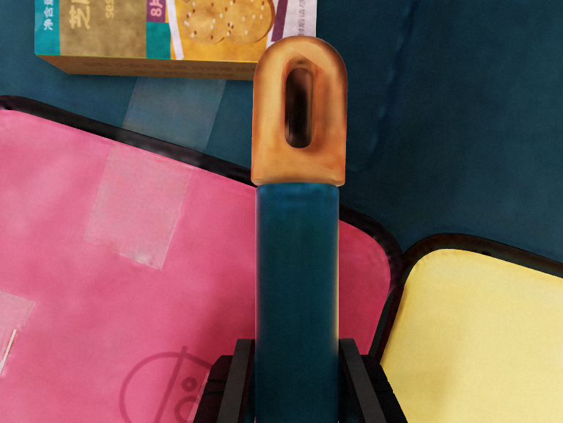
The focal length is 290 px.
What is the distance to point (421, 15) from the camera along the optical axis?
0.17m

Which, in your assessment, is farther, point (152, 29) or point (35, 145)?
point (35, 145)

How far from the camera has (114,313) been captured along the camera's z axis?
0.18m

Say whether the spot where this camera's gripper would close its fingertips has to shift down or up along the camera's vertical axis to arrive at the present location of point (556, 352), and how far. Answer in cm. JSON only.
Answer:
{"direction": "down", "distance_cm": 3.4}

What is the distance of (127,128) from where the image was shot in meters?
0.18

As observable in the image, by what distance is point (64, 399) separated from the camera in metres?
0.18

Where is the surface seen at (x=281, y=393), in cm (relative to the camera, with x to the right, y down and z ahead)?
(0.0, 5.2, 8.2)

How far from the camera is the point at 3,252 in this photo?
0.18 meters

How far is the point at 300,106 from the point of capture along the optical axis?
0.304ft

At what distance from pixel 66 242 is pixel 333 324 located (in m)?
0.18

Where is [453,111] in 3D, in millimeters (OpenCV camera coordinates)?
(107, -62, 178)

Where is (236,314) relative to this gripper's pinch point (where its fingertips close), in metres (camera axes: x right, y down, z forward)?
(-0.033, 0.010, 0.083)

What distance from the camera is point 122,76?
177 mm

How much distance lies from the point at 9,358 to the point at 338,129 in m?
0.24

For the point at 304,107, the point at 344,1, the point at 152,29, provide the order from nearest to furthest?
the point at 304,107 < the point at 152,29 < the point at 344,1

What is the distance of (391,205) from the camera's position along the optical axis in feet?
0.59

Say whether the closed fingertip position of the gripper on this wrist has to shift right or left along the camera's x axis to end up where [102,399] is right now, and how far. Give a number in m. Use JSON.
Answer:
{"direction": "left", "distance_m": 0.118}

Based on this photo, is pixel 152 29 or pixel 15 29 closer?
pixel 152 29

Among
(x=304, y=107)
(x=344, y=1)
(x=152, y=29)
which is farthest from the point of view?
(x=344, y=1)

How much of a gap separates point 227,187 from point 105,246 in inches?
3.32

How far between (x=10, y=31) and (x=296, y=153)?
0.705 ft

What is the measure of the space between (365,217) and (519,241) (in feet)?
0.33

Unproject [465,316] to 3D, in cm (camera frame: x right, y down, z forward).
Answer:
(11.6, 6.6, 18.0)

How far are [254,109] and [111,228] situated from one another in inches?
5.51

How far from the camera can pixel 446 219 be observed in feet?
0.59

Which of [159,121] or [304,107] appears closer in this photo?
[304,107]

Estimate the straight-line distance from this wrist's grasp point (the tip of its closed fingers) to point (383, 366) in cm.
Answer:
11.2
